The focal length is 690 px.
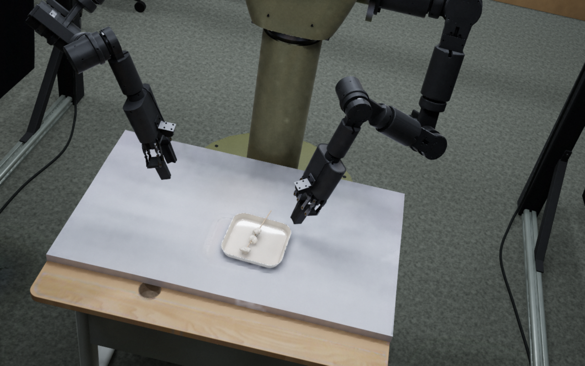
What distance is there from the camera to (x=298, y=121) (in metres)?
1.898

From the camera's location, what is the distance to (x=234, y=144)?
2364 mm

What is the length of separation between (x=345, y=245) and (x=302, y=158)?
67.5 cm

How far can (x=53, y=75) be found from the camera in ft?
9.069

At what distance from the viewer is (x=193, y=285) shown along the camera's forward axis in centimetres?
156.8

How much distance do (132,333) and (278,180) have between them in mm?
555

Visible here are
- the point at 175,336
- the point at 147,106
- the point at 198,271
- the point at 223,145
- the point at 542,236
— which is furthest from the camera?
the point at 542,236

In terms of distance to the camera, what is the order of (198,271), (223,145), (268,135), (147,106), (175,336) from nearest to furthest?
(147,106)
(198,271)
(175,336)
(268,135)
(223,145)

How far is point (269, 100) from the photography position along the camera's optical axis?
1.845 m

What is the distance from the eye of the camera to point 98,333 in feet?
5.963

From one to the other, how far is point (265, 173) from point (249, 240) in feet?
0.913

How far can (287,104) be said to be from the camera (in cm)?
184.2

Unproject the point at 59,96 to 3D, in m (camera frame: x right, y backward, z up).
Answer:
(-1.000, -2.962, 0.369)

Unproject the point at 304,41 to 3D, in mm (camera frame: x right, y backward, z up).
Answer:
(29, -1733, 355)

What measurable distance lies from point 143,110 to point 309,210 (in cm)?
45.3

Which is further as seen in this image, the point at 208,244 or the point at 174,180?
the point at 174,180

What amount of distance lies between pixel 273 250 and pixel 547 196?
1.520 meters

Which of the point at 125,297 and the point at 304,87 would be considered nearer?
the point at 125,297

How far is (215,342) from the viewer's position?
1.503 m

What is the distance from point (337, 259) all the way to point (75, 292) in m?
0.616

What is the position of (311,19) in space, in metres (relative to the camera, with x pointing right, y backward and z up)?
(0.045, -1.648, 0.390)

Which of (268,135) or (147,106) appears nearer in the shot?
(147,106)

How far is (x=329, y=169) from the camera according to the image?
156.2 cm
